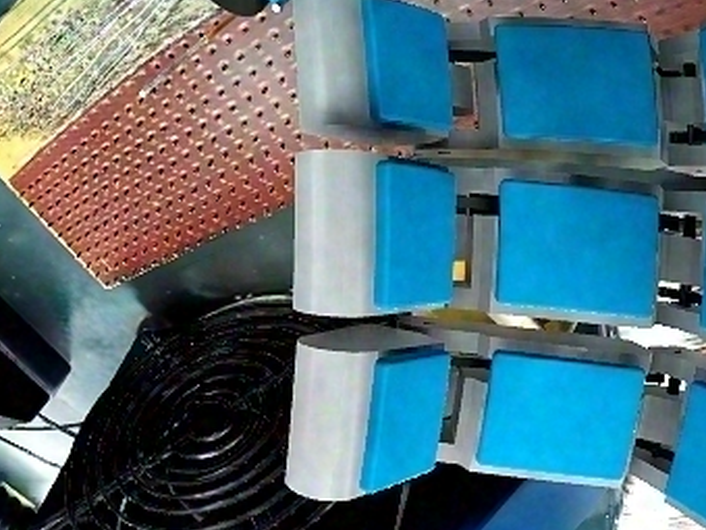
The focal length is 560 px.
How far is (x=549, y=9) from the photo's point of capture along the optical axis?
0.511ft

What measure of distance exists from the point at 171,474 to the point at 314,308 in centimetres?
17.7

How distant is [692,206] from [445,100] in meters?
0.05

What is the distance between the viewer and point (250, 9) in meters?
0.10

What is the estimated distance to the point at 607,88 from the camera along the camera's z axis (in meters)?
0.10

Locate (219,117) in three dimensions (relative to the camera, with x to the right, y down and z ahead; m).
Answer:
(-0.046, -0.054, 0.194)

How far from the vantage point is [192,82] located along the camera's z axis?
188 mm

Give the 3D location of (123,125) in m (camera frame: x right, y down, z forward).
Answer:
(-0.087, -0.057, 0.203)

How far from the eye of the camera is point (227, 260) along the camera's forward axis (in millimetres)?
266

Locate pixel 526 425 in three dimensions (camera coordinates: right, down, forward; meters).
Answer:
(0.034, 0.028, 0.100)

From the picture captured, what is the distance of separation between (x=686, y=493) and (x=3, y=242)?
0.34 meters

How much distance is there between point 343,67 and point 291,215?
0.16m

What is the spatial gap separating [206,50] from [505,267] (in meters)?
0.13

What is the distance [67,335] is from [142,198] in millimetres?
161

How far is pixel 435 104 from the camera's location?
96 mm

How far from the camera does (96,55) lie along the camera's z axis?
19.6 centimetres

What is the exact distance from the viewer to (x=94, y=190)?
22.5 centimetres

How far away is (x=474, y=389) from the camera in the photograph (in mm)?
105
